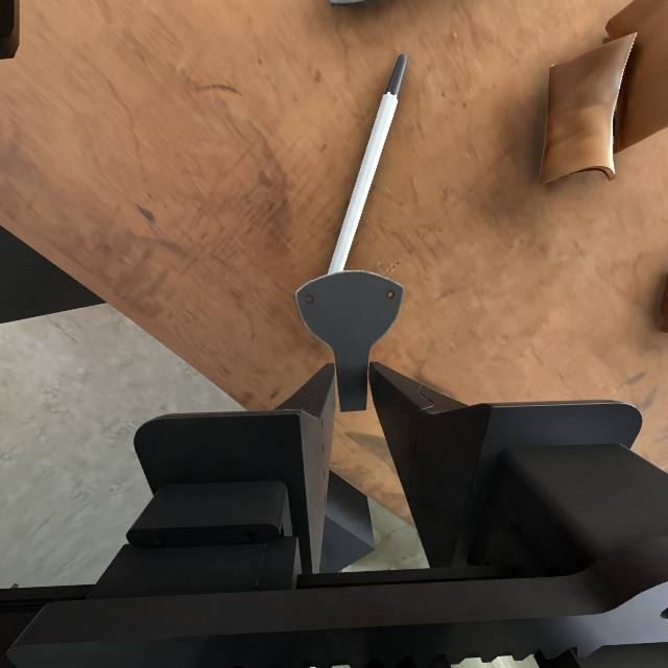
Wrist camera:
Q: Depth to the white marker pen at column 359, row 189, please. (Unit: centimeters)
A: 12.0 cm.
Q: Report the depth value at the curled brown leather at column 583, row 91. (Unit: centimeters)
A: 10.0 cm.
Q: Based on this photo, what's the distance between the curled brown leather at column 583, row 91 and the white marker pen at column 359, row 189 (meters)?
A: 0.107 m.
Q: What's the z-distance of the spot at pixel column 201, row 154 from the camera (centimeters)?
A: 12.0 cm.
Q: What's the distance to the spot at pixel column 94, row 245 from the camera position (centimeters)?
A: 13.3 cm.
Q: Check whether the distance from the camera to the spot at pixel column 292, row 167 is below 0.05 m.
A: Nope.
